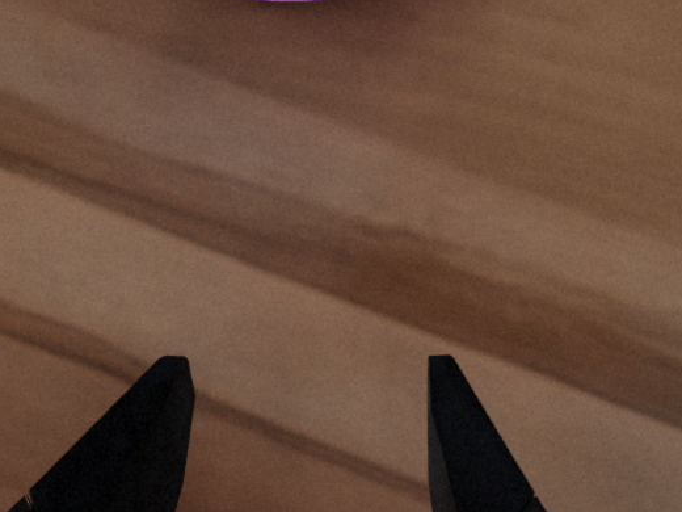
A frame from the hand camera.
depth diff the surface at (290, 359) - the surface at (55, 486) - 5.2in
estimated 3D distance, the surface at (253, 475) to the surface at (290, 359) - 1.5in
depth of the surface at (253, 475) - 10.0in
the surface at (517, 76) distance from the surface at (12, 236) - 6.1in
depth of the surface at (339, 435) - 9.7in
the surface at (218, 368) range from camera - 9.9in
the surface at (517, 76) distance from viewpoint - 8.7in
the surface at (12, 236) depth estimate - 10.1in
